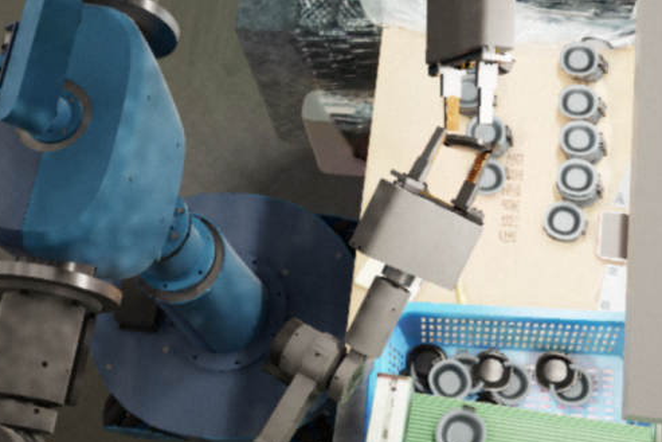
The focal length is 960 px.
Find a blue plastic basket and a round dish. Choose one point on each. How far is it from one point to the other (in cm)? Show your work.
Blue plastic basket: at (410, 333), depth: about 141.2 cm
Round dish: at (552, 368), depth: about 141.1 cm
Gap across the image: about 21.5 cm
Depth gap = 141.2 - 141.1 = 0.1 cm
Straight-line distance = sqrt(gap across the image^2 + depth gap^2) = sqrt(21.5^2 + 0.1^2) = 21.5 cm
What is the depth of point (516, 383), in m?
1.418
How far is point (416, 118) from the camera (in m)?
1.582
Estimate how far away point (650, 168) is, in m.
0.828
